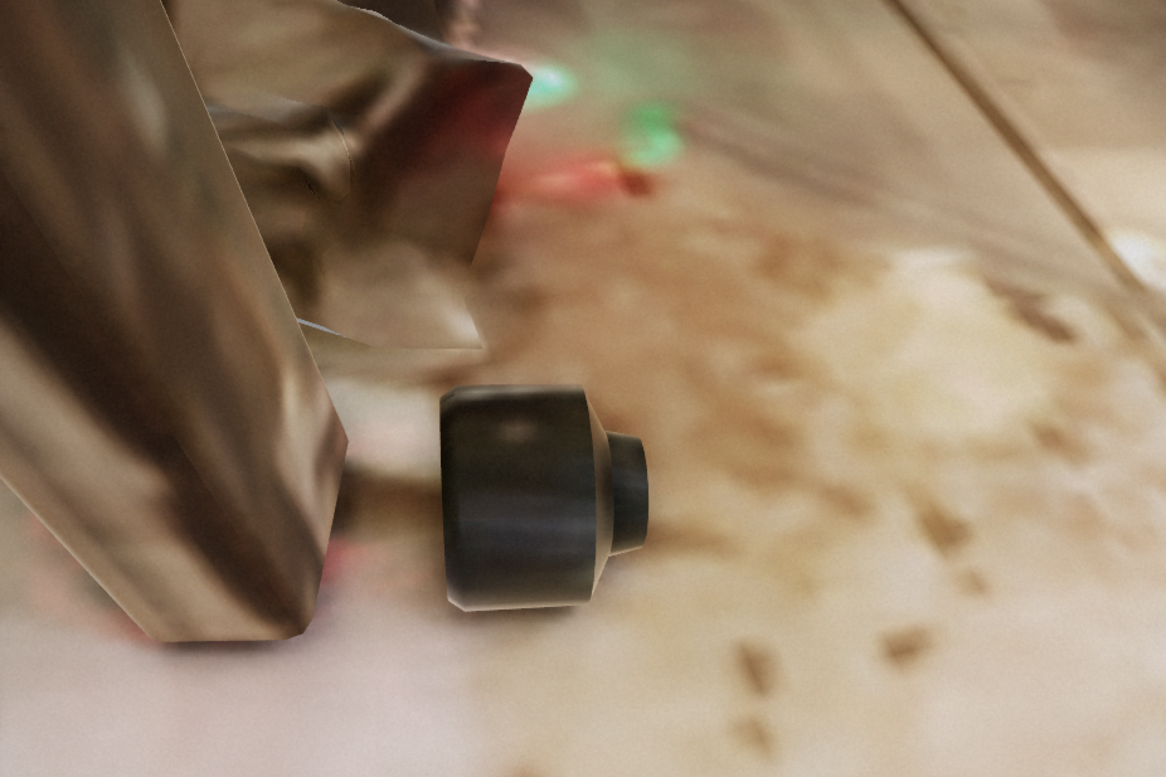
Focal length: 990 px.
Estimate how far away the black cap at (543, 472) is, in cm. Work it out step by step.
Real size: about 3.0 cm
Endpoints: (540, 384), (549, 606)
Apparent size = sqrt((549 - 540)^2 + (606 - 384)^2) = 222 px
Distance = focal length * real size / apparent size = 990 * 3.0 / 222 = 13.4 cm
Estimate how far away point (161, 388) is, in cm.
9.2
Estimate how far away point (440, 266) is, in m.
0.176
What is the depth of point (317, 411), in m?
0.134
